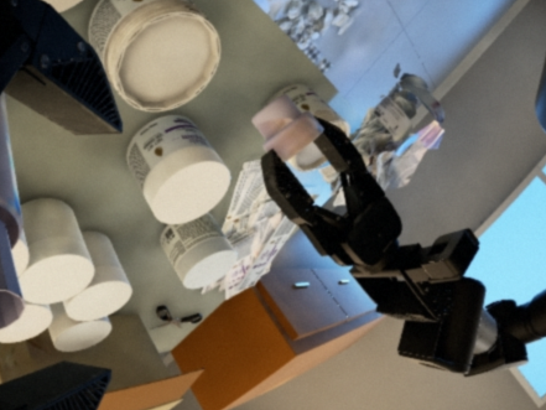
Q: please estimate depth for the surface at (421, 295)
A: 38.7 cm
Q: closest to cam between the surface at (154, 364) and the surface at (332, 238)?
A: the surface at (332, 238)
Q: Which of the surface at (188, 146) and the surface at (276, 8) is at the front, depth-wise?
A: the surface at (188, 146)
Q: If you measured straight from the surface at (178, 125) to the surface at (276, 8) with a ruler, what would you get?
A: 104.5 cm
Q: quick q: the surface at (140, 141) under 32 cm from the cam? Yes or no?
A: no
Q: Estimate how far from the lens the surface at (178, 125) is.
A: 43.7 cm
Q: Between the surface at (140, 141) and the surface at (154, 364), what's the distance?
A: 48.8 cm
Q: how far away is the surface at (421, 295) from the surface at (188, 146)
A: 30.1 cm
